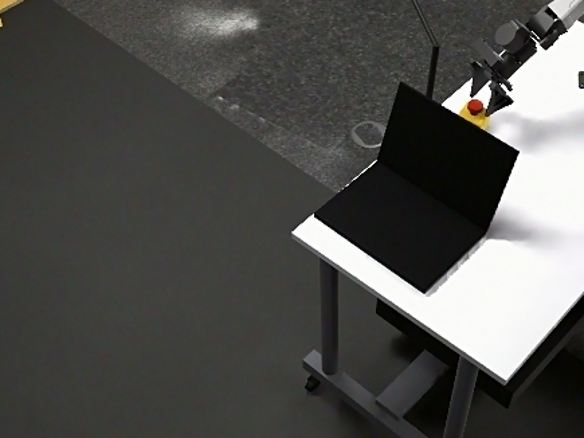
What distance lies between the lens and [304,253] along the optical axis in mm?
3296

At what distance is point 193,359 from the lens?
3031 millimetres

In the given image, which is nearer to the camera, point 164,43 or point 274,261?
point 274,261

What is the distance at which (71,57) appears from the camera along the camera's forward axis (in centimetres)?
393.1

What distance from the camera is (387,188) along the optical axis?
2.442 metres

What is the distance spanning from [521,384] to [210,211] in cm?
123.9

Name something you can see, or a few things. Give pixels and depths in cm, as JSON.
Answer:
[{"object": "laptop", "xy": [400, 207], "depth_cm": 240.3}]

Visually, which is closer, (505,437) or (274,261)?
(505,437)

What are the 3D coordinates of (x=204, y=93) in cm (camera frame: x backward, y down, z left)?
(-379.7, -47.4, 32.9)

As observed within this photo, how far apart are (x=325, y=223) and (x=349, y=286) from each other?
33.70 inches

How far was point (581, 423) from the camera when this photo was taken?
9.458 feet

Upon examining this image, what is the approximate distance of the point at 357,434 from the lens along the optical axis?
286.4 cm

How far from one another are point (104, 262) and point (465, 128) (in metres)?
1.449

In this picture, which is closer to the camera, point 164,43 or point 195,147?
point 195,147

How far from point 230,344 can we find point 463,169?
3.488ft

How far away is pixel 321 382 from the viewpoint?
2.893m

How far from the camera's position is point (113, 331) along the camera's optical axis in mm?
3098

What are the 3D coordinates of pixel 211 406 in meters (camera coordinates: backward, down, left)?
(-2.926, 0.546, 0.234)
